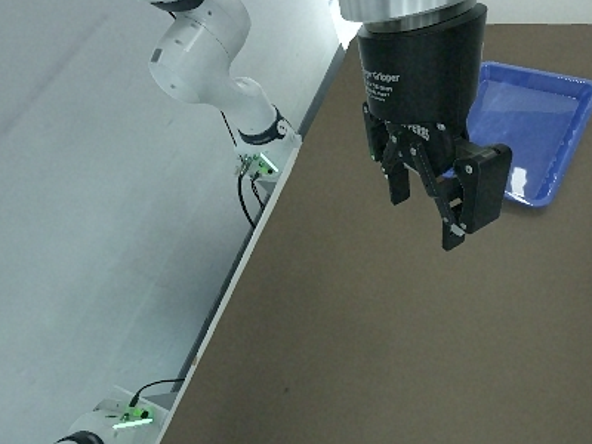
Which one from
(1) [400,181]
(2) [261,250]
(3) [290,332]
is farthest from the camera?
(2) [261,250]

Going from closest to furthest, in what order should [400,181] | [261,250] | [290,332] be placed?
[400,181], [290,332], [261,250]

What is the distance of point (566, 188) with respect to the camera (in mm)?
423

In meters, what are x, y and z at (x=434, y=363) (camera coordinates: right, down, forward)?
(0.241, 0.244, 0.412)

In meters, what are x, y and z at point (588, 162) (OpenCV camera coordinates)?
(0.577, -0.118, 0.424)

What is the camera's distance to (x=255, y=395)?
53.3cm

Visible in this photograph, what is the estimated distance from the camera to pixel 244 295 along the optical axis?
0.64m

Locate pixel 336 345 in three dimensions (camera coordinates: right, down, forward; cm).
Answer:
(8.8, 23.6, 50.2)

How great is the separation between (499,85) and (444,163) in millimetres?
628

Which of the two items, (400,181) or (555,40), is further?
(555,40)

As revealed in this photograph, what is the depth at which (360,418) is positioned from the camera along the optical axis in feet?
1.42

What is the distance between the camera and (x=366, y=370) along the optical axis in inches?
18.08

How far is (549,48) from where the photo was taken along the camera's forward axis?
0.57 m

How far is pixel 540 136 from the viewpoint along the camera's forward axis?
48.5cm

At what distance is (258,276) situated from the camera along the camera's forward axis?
0.65 meters

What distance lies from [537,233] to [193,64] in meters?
0.71

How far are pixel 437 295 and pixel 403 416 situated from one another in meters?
0.21

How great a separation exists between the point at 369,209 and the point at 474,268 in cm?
24.8

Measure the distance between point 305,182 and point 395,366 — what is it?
45.3 cm

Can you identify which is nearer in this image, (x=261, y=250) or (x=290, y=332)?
(x=290, y=332)

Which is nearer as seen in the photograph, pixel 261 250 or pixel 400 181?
pixel 400 181

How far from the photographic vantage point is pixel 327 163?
70.0 cm

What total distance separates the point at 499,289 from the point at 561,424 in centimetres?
21.0
